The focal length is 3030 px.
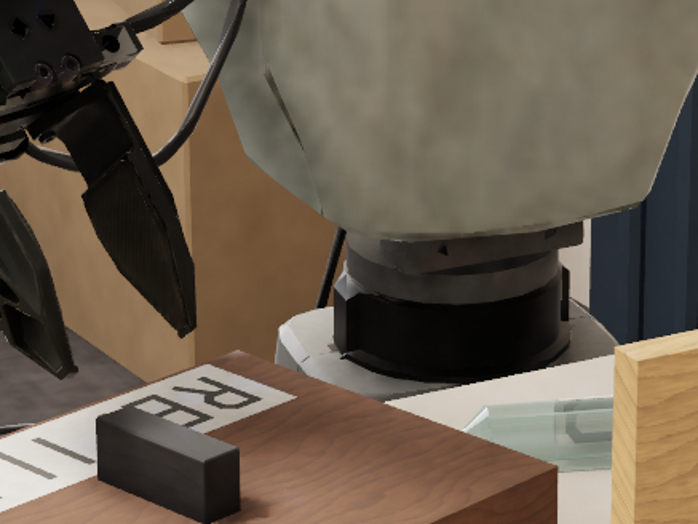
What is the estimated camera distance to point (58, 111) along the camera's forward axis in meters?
0.883

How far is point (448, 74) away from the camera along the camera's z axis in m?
1.091

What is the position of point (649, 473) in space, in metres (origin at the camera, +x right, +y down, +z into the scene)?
(0.067, 0.047, 0.676)

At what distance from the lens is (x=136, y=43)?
2.892 feet

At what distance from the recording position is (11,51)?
33.02 inches

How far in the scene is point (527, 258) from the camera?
3.869 ft

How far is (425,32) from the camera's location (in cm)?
108.2

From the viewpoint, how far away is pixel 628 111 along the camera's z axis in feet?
3.711

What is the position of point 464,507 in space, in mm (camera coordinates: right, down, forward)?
(32, 68, 844)

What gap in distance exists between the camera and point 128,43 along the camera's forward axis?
880 mm

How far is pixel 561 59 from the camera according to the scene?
1.105 metres
